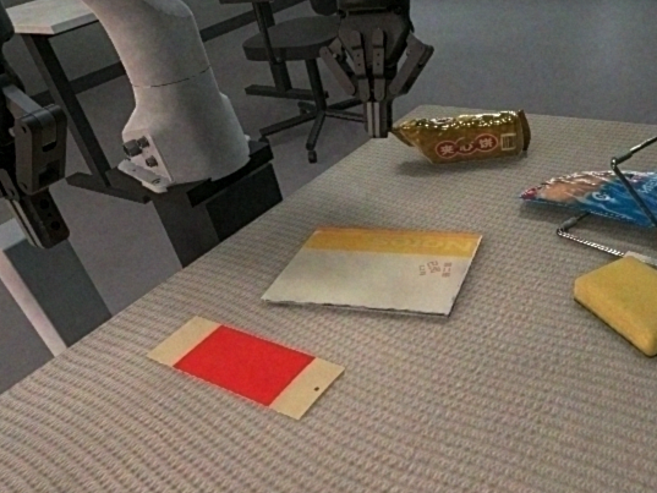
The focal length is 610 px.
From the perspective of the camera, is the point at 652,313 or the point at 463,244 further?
the point at 463,244

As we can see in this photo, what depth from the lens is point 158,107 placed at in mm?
917

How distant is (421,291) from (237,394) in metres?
0.205

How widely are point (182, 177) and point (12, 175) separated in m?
0.531

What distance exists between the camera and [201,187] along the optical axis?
94.3 cm

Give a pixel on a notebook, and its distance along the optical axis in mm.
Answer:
(409,283), 639 mm

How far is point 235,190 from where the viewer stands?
0.977m

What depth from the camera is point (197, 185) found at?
938 millimetres

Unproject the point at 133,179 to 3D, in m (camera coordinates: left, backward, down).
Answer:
(0.287, -1.008, -0.097)

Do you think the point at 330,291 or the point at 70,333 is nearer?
the point at 330,291

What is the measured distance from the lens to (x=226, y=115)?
0.968 metres

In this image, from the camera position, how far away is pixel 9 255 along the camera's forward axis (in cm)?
87.7

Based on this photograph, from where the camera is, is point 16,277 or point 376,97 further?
point 16,277

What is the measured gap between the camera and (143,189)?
3.289 feet

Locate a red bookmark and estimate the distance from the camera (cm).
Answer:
(228, 359), 61.3 cm

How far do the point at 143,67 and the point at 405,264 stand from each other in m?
0.464

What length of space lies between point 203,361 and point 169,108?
43.1 cm

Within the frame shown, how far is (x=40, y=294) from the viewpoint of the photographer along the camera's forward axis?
3.002ft

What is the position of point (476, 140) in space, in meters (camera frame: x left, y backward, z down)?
(-0.205, -0.835, -0.144)

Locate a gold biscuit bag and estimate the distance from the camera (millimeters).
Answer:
(437, 142), 848 millimeters
